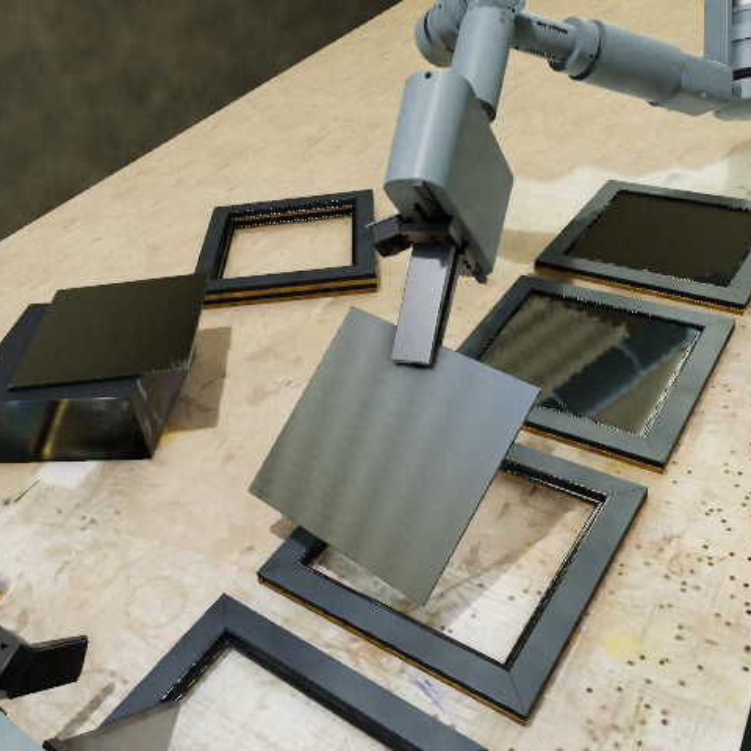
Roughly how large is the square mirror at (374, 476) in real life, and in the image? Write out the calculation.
Actual size: about 15.9 cm
Endpoints: (335, 549), (445, 347)
Size in pixels = sqrt((445 - 335)^2 + (549 - 347)^2) = 230 px
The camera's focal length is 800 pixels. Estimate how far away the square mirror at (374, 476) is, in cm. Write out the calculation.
Distance = focal length * actual size / size in pixels = 800 * 15.9 / 230 = 55.3 cm
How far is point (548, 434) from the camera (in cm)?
66.1
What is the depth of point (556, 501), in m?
0.611
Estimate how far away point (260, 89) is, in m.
1.481
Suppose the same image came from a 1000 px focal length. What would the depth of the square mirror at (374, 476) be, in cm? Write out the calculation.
Distance = focal length * actual size / size in pixels = 1000 * 15.9 / 230 = 69.1 cm
